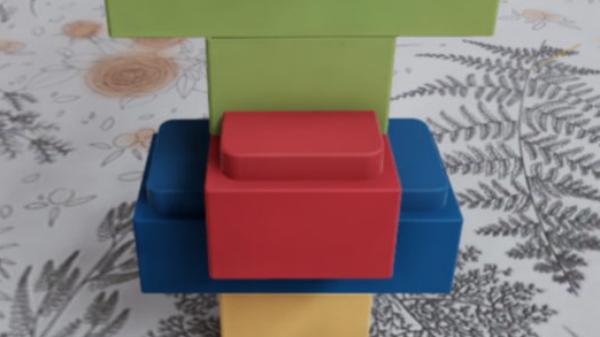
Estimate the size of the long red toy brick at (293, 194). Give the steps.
Physical size ≈ 3.1 cm
Edges: (204, 194), (401, 194)
Size in the image = 401 - 204 = 197 px
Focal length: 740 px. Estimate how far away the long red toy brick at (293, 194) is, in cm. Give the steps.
Depth = focal length · physical size / size in the image = 740 · 3.1 / 197 = 11.6 cm
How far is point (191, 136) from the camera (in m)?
0.159
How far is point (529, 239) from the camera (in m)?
0.223
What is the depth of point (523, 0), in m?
0.382
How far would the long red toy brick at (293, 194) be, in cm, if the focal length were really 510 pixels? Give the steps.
Depth = focal length · physical size / size in the image = 510 · 3.1 / 197 = 8.0 cm
